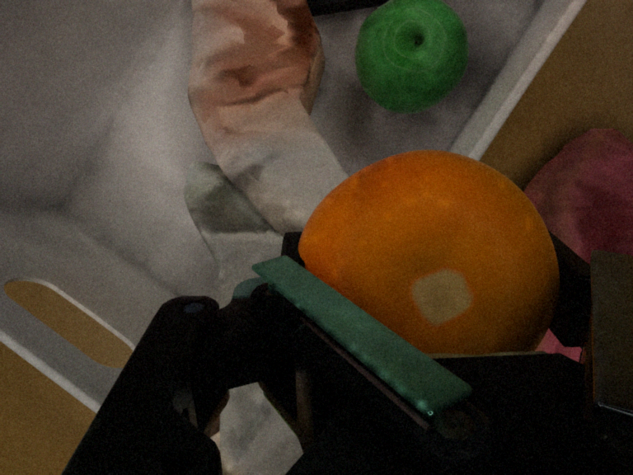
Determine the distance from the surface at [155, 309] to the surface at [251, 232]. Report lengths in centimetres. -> 11.8cm
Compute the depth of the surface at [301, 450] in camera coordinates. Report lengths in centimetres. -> 23.7cm
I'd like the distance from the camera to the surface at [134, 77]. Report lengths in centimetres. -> 41.1cm
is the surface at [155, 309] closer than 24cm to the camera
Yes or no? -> no
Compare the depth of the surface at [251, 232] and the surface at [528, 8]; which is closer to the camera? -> the surface at [251, 232]
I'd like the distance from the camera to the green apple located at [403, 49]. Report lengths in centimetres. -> 31.5cm
